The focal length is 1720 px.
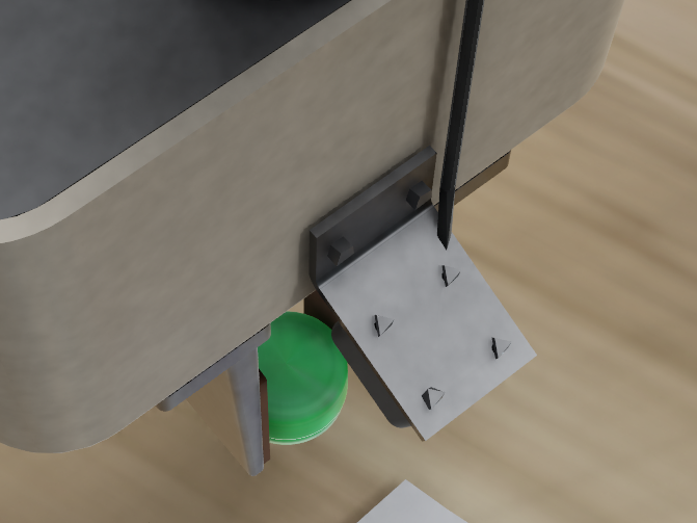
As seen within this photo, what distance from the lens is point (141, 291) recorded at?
0.269 m

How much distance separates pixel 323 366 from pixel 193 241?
0.143 m

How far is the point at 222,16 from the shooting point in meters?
0.251

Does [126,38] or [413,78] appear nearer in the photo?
[126,38]

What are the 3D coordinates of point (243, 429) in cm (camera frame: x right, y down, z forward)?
(-2.3, 3.7, 37.8)

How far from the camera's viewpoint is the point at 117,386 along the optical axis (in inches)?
11.44

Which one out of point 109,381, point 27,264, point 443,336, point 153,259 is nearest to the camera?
point 27,264

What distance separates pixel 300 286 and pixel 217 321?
0.021 metres

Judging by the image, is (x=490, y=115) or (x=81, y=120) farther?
(x=490, y=115)

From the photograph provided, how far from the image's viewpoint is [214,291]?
11.36 inches

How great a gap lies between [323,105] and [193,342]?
57mm

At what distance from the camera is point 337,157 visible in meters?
0.282

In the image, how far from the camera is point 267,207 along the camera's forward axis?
0.911 ft

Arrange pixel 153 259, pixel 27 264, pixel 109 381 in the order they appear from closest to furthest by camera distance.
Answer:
pixel 27 264, pixel 153 259, pixel 109 381

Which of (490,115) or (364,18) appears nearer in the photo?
(364,18)

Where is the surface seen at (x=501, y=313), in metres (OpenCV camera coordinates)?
(0.028, 0.010, 0.317)

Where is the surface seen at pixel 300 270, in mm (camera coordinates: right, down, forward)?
(-9, 2, 308)

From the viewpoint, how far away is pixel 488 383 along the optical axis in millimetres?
314

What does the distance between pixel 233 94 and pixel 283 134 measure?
0.019 meters

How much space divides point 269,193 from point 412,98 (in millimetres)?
30

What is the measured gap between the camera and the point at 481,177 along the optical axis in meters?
0.347

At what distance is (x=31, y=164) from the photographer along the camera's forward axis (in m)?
0.238
